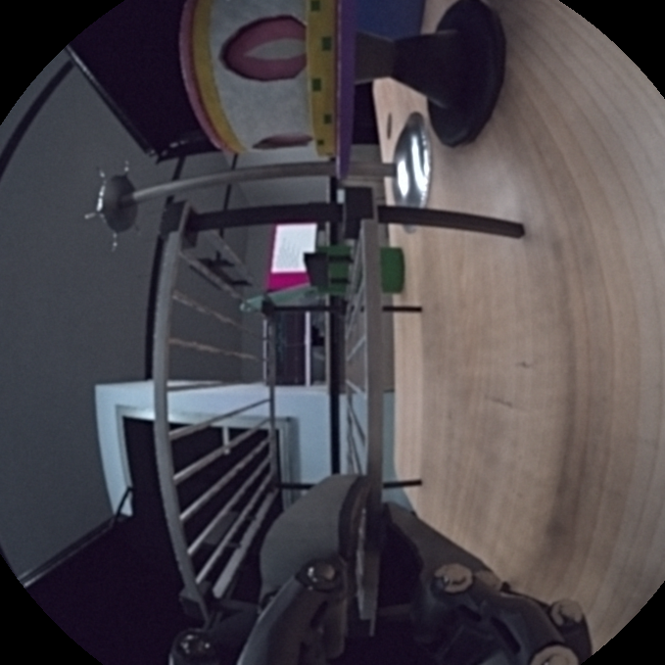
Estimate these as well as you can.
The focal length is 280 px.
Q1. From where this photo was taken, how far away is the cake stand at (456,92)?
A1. 11.4 centimeters

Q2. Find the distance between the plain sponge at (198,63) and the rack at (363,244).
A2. 11.9 centimeters

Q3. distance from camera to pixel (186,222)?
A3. 9.9 centimeters

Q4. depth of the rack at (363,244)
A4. 9.2 centimeters

